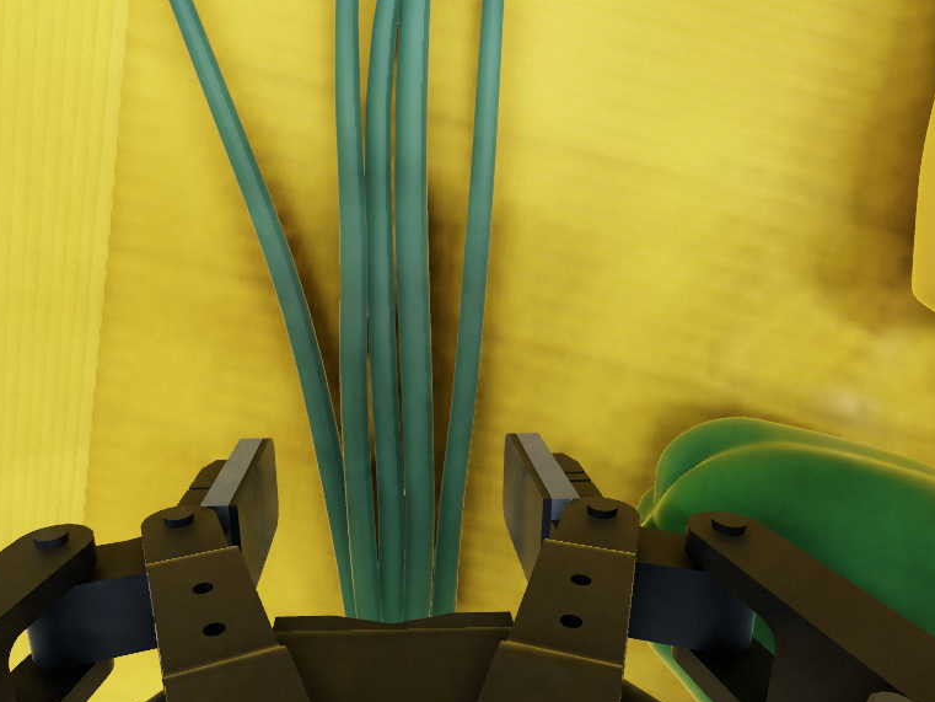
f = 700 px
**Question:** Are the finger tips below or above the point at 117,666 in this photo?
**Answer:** Above

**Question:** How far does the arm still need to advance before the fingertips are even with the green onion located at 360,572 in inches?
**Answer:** 0.3 inches

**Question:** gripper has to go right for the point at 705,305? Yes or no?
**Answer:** Yes

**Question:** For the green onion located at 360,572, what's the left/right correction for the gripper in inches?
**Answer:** 0.3 inches left

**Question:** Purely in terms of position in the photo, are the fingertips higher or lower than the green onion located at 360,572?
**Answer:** Higher

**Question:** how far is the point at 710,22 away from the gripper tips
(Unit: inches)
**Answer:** 4.6 inches

